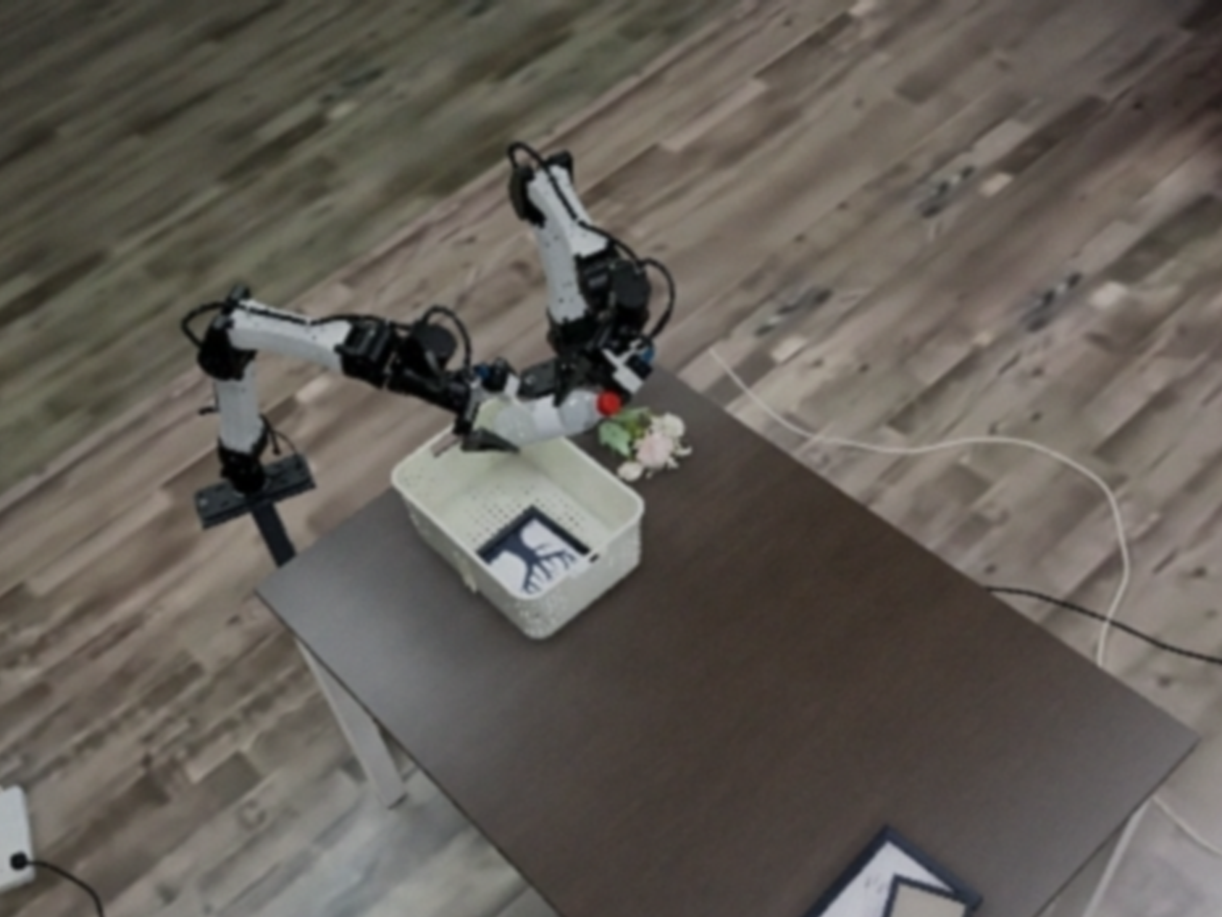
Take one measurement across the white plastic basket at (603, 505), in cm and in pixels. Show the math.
Real span ~ 27.6 cm
Edges: (456, 569), (584, 454)
Span in the image = sqrt((584 - 456)**2 + (569 - 454)**2) = 172 px
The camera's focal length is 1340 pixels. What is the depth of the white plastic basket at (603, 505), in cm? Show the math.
Depth = focal length * real span / span in the image = 1340 * 27.6 / 172 = 215.0 cm
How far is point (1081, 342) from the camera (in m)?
3.31
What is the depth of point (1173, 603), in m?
2.83
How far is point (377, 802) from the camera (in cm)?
282.8
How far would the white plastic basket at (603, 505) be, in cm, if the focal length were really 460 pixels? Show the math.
Depth = focal length * real span / span in the image = 460 * 27.6 / 172 = 73.8 cm
